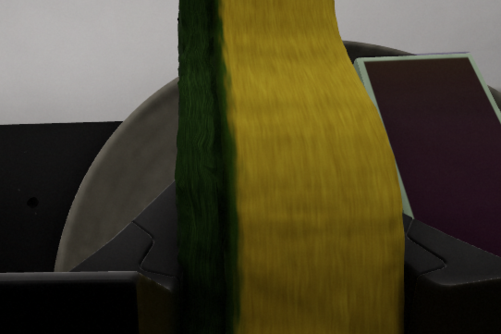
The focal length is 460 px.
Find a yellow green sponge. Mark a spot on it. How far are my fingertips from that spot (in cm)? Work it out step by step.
Where the fingertips would meet: at (242, 187), depth: about 11.0 cm
Yellow green sponge: at (285, 212), depth: about 5.8 cm
Ahead = object depth - fingertip depth = 5.8 - 11.0 = -5.2 cm
Right of the fingertips: about 0.0 cm
Down from the fingertips: about -0.6 cm
Distance = sqrt(ahead^2 + right^2 + down^2) = sqrt((-5.2)^2 + 0.0^2 + (-0.6)^2) = 5.2 cm
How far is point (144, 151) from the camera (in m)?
0.19
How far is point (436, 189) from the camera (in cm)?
12.1
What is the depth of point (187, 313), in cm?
6.0
